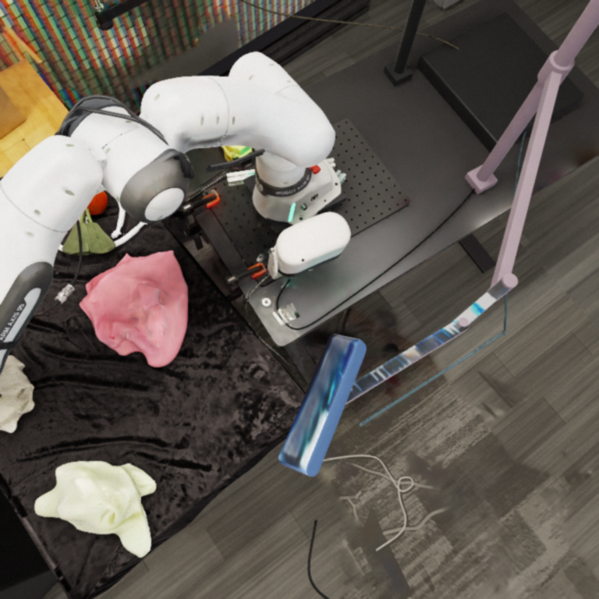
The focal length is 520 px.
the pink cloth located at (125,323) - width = 0.231 metres
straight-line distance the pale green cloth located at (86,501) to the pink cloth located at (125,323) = 0.371 metres
